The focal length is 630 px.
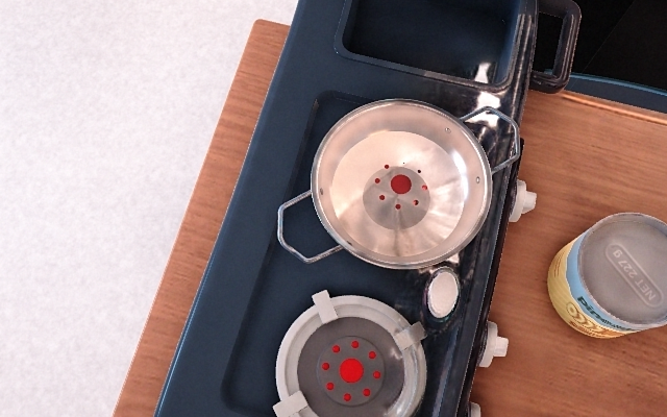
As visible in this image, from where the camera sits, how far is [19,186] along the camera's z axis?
115.2 cm

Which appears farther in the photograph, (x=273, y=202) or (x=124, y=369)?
(x=124, y=369)

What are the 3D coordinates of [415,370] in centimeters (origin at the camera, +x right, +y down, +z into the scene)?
(4.4, 8.8, 34.2)

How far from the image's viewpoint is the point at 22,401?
1.039 meters

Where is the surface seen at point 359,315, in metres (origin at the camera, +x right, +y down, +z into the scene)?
(0.014, 0.060, 0.352)

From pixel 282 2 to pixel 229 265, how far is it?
1003 mm

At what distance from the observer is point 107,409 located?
1.034 meters

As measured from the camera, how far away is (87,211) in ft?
3.726

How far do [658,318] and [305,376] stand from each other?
19.6 centimetres

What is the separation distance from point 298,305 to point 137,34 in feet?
3.402

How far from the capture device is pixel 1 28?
49.27 inches

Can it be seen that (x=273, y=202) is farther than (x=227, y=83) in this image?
No

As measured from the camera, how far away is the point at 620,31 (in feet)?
3.377

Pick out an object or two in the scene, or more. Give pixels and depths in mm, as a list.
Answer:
- pot (347, 165): 370 mm

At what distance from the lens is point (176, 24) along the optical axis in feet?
4.098

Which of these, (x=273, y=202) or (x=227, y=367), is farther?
(x=273, y=202)

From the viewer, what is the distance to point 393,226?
0.365 metres

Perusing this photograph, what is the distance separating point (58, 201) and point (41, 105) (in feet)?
0.659
